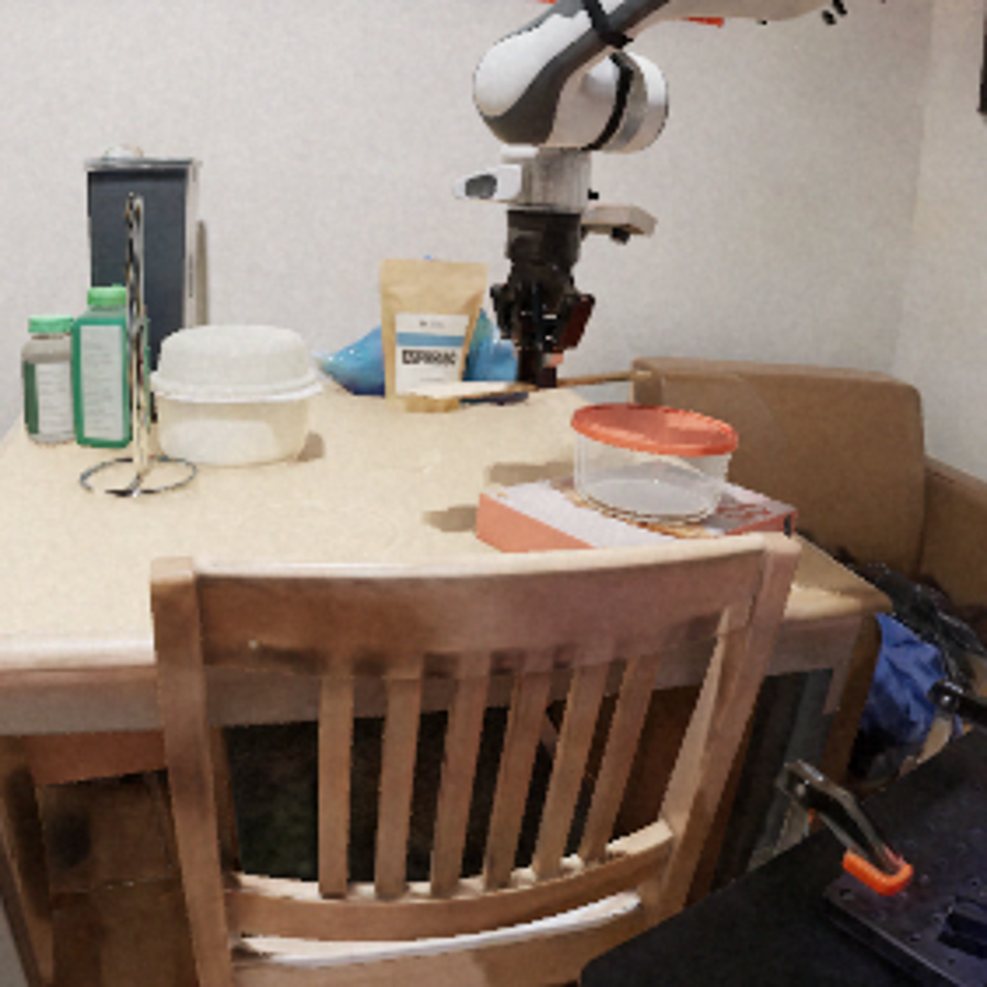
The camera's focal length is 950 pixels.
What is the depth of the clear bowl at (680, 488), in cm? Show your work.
Physical size ≈ 13.5 cm
Edge pixels: (574, 473), (720, 490)
Size in pixels = sqrt((720 - 574)^2 + (490 - 473)^2) = 147 px
Distance from the camera = focal length * physical size / size in pixels = 950 * 13.5 / 147 = 87.2 cm
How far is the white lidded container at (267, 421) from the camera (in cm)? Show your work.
Physical size ≈ 17.8 cm
Edge pixels: (158, 430), (307, 424)
Size in pixels = sqrt((307 - 158)^2 + (430 - 424)^2) = 149 px
Distance from the camera = focal length * physical size / size in pixels = 950 * 17.8 / 149 = 113.5 cm
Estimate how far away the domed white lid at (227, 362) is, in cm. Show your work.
Physical size ≈ 17.6 cm
Edge pixels: (158, 362), (307, 362)
Size in pixels = 307 - 158 = 149 px
Distance from the camera = focal length * physical size / size in pixels = 950 * 17.6 / 149 = 112.2 cm
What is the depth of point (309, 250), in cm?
146.1
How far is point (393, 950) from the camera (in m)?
0.81
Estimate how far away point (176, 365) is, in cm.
103.0
